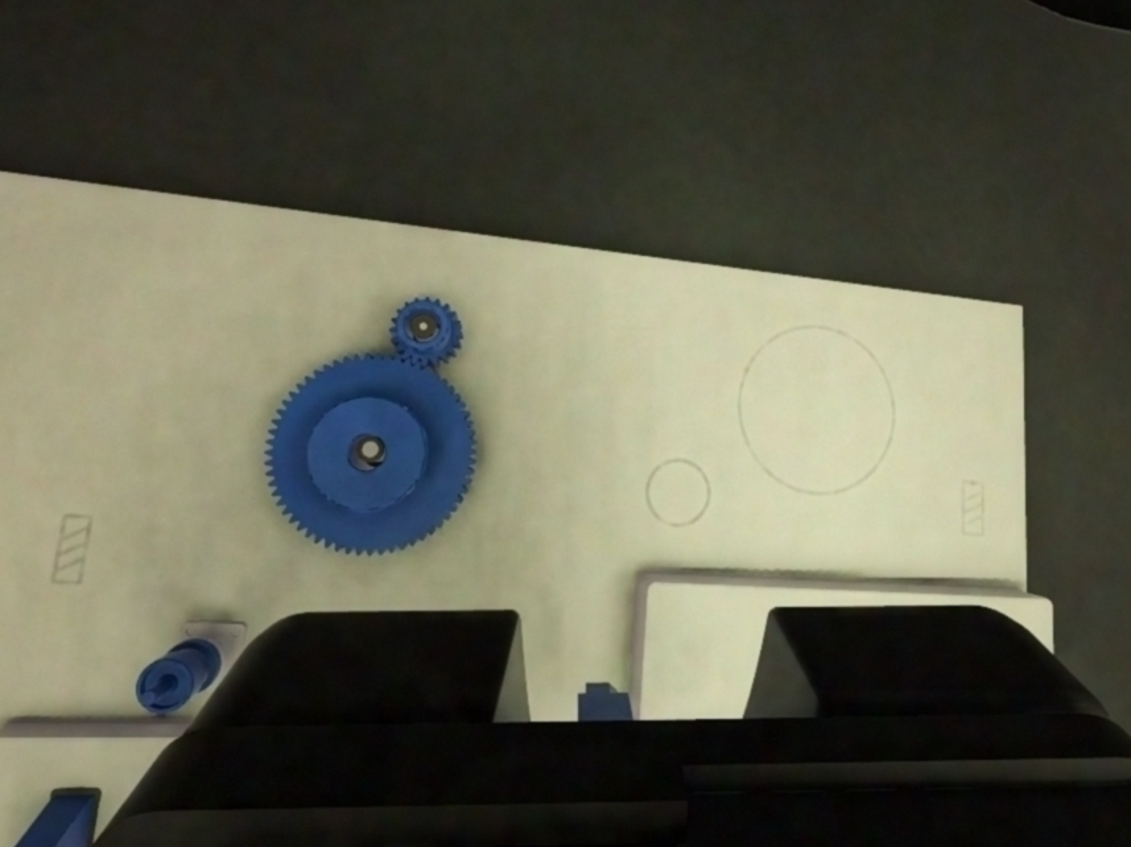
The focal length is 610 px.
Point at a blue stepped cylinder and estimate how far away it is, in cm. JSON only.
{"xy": [170, 678], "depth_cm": 15.7}
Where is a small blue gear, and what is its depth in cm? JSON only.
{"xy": [404, 319], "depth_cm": 18.3}
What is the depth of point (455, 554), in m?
0.197
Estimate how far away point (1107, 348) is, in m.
0.258
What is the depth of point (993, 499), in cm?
23.3
